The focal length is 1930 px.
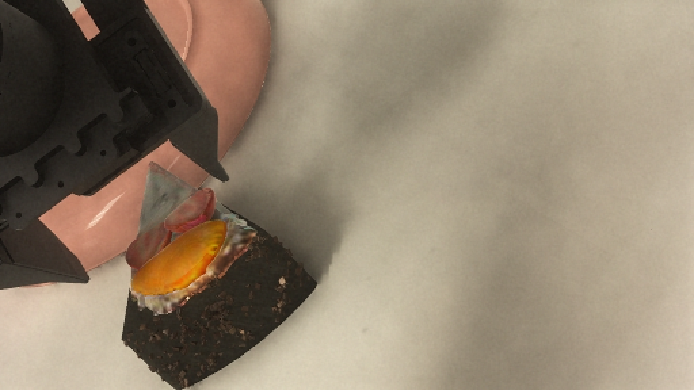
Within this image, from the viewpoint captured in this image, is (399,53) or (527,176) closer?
(527,176)

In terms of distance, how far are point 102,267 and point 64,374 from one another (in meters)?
0.061

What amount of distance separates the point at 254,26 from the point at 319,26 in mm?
34

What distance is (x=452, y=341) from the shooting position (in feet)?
2.426

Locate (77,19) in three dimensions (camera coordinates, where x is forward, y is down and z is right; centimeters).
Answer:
(102.2, -9.3, -14.3)

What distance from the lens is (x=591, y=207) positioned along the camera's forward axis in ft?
2.429

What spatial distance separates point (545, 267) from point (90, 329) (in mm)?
249

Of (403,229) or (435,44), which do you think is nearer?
(403,229)

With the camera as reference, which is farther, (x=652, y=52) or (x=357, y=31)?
(x=357, y=31)

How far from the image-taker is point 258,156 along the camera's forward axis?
0.895 m

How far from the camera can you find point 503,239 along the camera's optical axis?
0.759 metres

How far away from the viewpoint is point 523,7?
2.774 feet

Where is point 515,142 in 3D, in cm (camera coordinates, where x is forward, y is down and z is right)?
(79.1, -2.1, 6.9)

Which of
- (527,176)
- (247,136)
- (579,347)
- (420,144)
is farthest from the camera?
(247,136)

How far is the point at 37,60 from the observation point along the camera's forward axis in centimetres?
69.5

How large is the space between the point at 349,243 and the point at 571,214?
0.366ft

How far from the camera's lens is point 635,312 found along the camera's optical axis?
69.3 centimetres

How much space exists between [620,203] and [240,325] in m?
0.171

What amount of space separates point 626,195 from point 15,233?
242mm

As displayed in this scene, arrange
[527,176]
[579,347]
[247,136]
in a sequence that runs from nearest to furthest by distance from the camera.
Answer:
[579,347] → [527,176] → [247,136]

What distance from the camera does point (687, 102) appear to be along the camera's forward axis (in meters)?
0.745

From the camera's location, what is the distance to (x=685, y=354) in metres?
0.667

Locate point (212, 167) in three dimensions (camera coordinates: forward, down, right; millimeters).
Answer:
(778, -11, -54)
